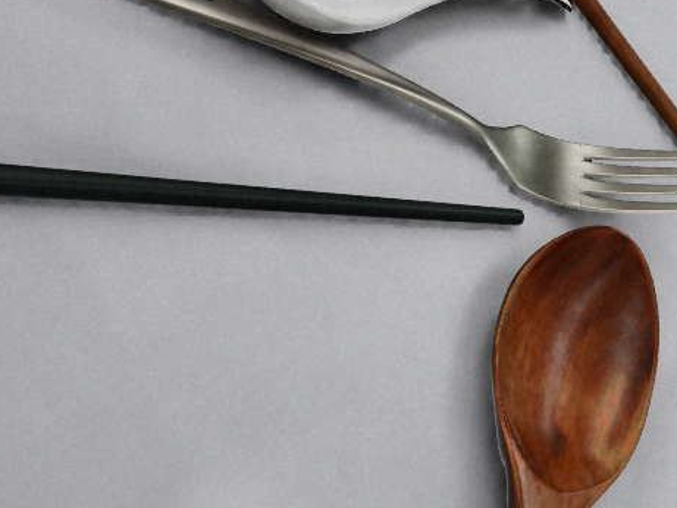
A string stretched from point (x=538, y=173) to the brown wooden chopstick @ (x=635, y=66) would measure 7cm.
Of the brown wooden chopstick @ (x=635, y=66) and the brown wooden spoon @ (x=564, y=432), the more remote from the camera is the brown wooden chopstick.
The steel fork @ (x=520, y=150) and the brown wooden spoon @ (x=564, y=432) sit about 8cm from each other.
From the viewpoint of this photo, the steel fork @ (x=520, y=150) is 17cm away.
